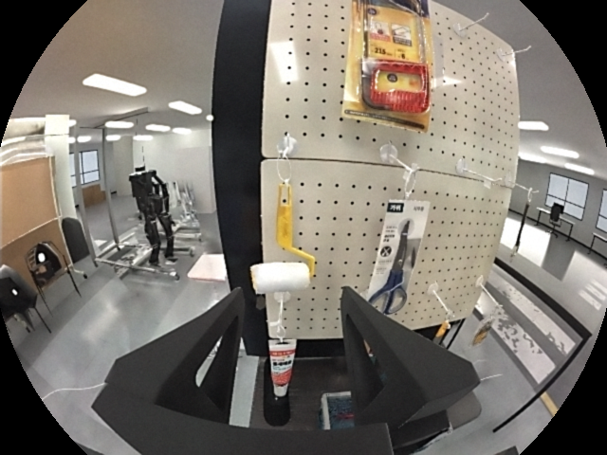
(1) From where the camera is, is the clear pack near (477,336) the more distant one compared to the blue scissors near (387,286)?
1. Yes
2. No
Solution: 1
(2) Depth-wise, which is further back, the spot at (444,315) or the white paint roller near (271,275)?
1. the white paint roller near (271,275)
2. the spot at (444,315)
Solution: 2
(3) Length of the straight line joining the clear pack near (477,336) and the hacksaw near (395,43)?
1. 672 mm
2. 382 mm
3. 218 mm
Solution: 1
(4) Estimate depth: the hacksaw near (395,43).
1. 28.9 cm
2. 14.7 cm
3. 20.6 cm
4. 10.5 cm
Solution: 3
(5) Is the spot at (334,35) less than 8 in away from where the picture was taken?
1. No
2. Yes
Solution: 1
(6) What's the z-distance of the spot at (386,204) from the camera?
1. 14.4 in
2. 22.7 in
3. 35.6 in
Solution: 1
